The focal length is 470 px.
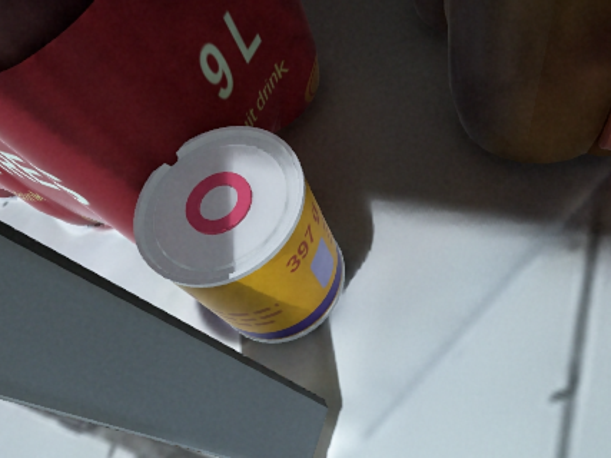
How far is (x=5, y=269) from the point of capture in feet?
0.336

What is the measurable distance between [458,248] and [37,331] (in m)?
0.201

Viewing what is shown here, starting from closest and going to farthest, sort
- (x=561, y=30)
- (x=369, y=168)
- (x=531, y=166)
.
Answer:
(x=561, y=30) → (x=531, y=166) → (x=369, y=168)

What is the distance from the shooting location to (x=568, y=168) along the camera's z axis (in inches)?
10.03

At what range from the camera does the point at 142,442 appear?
24.7 centimetres

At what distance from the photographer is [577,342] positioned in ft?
0.704

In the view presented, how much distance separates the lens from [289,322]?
0.759 ft

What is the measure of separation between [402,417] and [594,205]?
14.5cm

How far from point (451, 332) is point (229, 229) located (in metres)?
0.121

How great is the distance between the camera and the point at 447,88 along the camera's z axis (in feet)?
0.990

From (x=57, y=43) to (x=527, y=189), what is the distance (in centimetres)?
22.9

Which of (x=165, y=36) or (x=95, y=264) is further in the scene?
(x=95, y=264)

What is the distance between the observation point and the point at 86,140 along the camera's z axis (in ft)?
0.621

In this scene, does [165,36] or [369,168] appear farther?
[369,168]

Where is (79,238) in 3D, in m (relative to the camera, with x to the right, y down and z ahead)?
(-0.155, 0.006, 0.325)

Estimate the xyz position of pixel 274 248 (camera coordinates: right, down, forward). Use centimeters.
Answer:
(-1.2, 0.7, 17.8)

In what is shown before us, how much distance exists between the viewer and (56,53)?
6.41 inches
